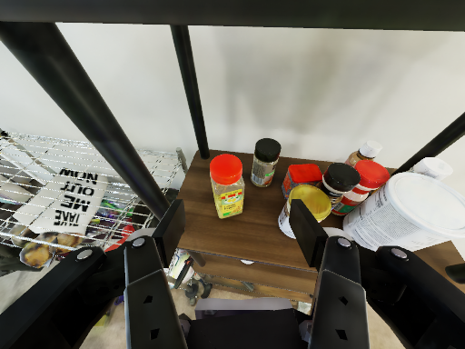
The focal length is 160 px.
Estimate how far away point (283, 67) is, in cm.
40.8
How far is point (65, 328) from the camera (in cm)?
6.1
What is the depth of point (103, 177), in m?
0.925
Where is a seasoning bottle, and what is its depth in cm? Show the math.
Pixel: (228, 201)
Endpoints: (213, 195), (244, 190)
Apparent span = √((244 - 213)² + (195 - 190)²) = 31 px
Actual span ≈ 6.2 cm
Distance from the camera = focal length · actual span / apparent span = 160 · 6.2 / 31 = 32.0 cm
